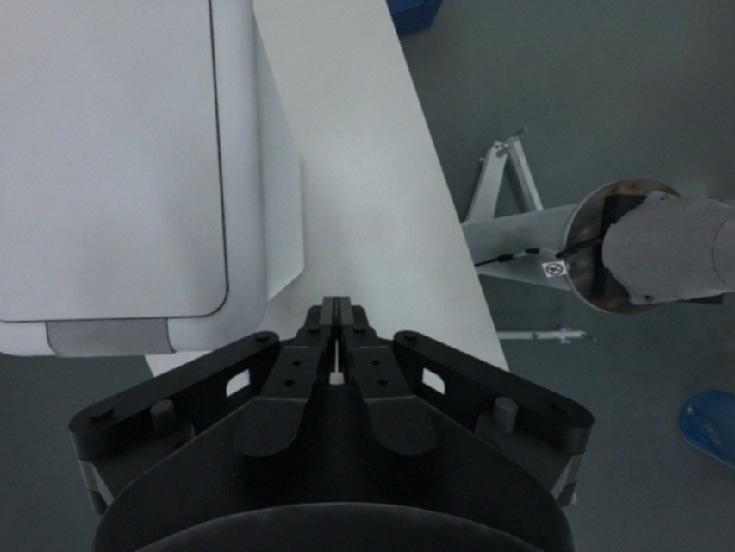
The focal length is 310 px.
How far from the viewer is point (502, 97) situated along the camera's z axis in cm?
126.5

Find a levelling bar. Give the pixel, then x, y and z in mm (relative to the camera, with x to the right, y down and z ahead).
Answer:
(510, 335), at (548, 229, 1241)

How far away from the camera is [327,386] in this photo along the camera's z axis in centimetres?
8.6

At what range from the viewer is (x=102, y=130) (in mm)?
165

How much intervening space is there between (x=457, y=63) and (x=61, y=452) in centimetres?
233.5

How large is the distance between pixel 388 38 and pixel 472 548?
617 mm

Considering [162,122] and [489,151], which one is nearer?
[162,122]

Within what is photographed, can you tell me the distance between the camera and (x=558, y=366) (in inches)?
54.75

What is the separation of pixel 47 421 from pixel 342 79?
5.897 feet

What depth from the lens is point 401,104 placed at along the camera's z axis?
0.50 metres

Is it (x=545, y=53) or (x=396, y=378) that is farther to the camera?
(x=545, y=53)

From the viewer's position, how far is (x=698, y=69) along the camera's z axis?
1325 mm

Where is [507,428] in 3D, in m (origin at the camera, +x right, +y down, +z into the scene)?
(0.034, 0.038, 0.080)

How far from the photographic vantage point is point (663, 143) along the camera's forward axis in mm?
1340

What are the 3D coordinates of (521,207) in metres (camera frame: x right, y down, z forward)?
(0.623, -0.283, 1.312)

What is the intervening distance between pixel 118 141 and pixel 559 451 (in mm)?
243

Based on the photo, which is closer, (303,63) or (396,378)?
(396,378)

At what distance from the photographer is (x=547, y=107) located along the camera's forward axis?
1.28 meters
